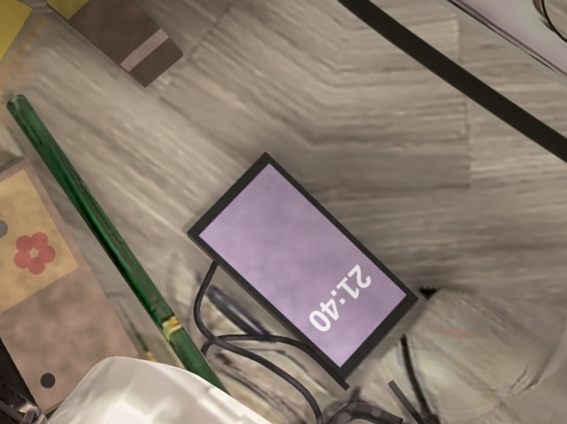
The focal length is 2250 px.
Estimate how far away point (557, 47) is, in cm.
140.7
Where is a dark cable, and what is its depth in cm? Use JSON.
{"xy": [371, 410], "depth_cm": 160.1}
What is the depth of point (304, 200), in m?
1.637
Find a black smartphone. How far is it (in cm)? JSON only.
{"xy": [284, 217], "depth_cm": 163.4}
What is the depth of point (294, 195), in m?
1.638
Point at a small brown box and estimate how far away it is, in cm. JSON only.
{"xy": [137, 46], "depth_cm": 166.5}
